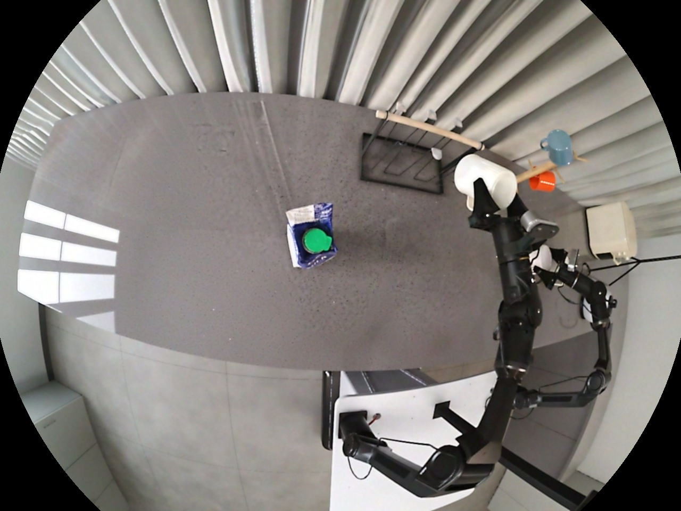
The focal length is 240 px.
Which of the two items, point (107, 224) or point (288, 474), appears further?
point (288, 474)

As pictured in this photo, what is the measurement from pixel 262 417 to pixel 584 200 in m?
2.179

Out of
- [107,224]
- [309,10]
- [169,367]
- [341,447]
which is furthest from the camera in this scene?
[169,367]

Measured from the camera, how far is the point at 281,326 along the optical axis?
1.568 ft

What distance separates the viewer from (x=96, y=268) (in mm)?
390

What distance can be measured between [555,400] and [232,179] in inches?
42.30

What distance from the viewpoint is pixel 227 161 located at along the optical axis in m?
0.484

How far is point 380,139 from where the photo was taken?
56.3 centimetres

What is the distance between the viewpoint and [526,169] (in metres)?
0.685

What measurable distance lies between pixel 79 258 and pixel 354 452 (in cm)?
84.3

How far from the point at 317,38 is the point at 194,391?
1710mm

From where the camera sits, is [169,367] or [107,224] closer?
[107,224]

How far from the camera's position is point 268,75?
1.457 ft

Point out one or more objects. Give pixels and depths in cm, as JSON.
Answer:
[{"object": "blue mug", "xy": [557, 137], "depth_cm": 35.3}, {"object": "wooden mug tree", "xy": [545, 165], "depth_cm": 46.1}, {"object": "cup rack", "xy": [480, 145], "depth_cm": 41.4}]

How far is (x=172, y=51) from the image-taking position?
1.173 feet

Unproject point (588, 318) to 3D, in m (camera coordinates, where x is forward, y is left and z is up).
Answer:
(0.665, -1.146, -0.292)

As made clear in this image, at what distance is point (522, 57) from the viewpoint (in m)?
0.264

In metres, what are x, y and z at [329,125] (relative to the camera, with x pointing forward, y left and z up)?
(0.540, 0.027, 0.323)
